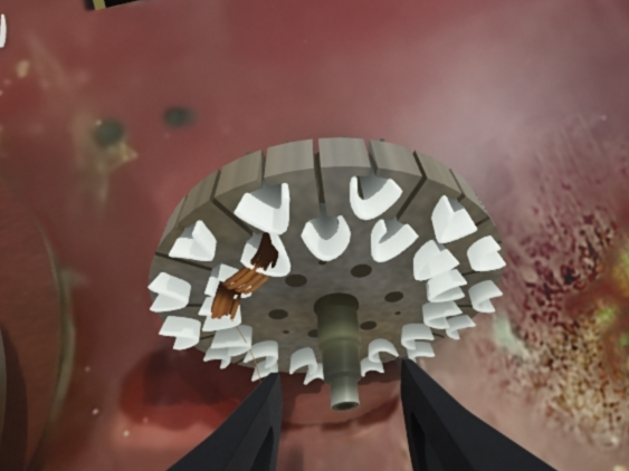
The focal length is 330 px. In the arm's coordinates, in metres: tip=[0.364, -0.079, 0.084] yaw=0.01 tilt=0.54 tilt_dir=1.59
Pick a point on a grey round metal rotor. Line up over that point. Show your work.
Grey round metal rotor: at (336, 307)
Spot straight below the gripper: (341, 375)
Offset right in the image ≈ -0.001 m
Offset up in the image ≈ 0.022 m
Image right, in the arm's axes = (cos(yaw), sin(yaw)) = (cos(0.01), sin(0.01)) = (1.000, 0.010)
Image up, in the arm's axes = (-sin(yaw), cos(yaw)) = (-0.010, 1.000)
Move = offset right × image right + offset up × image up = -0.001 × (1.000, 0.010) + 0.022 × (-0.010, 1.000) = (-0.001, 0.022) m
New position = tip + move = (0.364, -0.079) + (-0.001, 0.022) = (0.363, -0.057) m
Length of the move = √((-0.001)² + 0.022²) = 0.022 m
Lined up before the move (within 0.02 m)? 0.022 ≥ 0.02, so no
